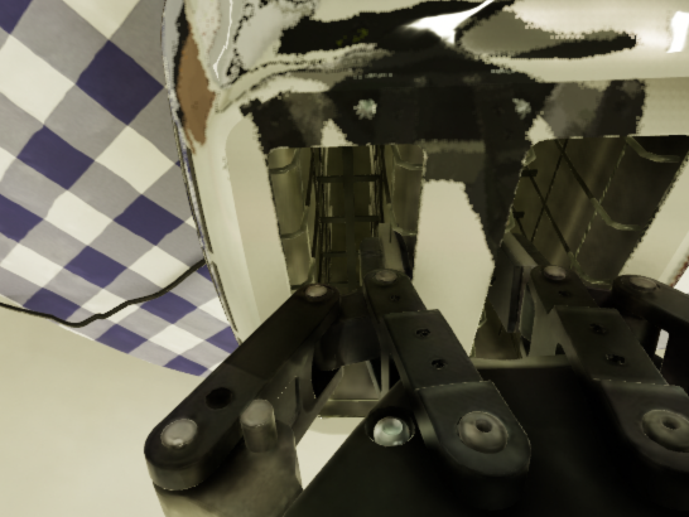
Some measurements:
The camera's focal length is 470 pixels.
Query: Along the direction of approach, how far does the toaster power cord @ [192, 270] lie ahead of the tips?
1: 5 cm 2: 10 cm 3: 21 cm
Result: 3
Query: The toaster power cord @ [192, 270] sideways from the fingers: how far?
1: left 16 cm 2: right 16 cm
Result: 1
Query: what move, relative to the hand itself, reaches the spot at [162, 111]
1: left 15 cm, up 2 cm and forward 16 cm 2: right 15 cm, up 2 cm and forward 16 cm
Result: 1
